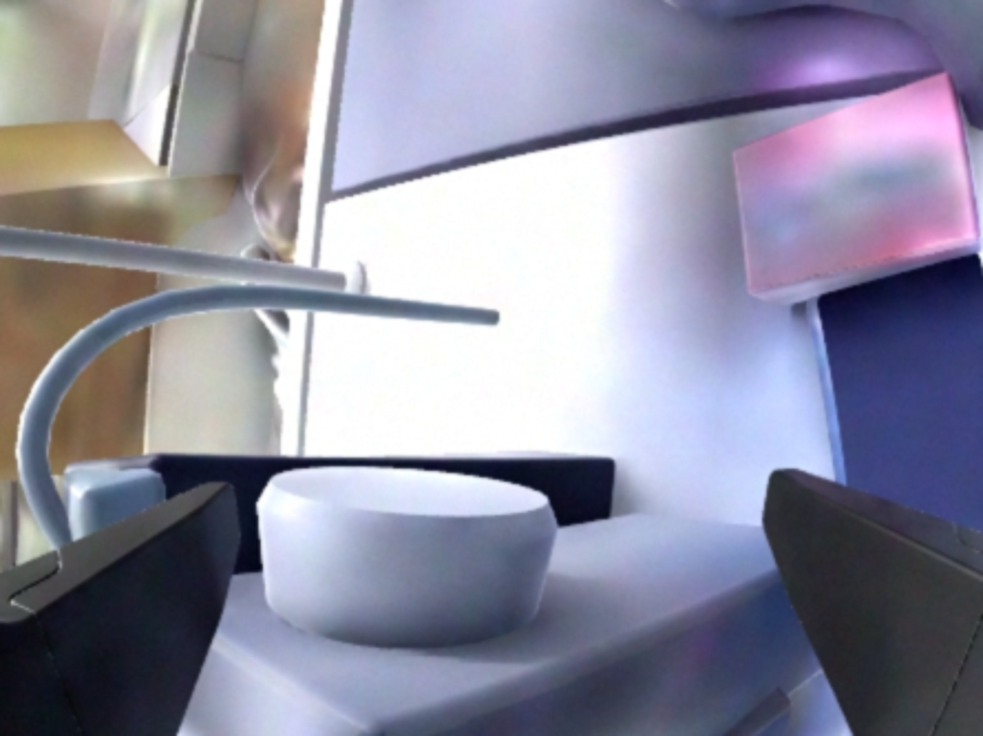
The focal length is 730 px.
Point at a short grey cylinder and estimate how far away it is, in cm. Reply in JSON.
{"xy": [447, 538], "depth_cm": 13.6}
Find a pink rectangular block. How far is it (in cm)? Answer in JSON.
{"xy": [880, 160], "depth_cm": 19.8}
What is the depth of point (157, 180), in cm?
74.4
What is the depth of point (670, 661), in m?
0.15
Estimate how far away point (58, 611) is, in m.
0.06
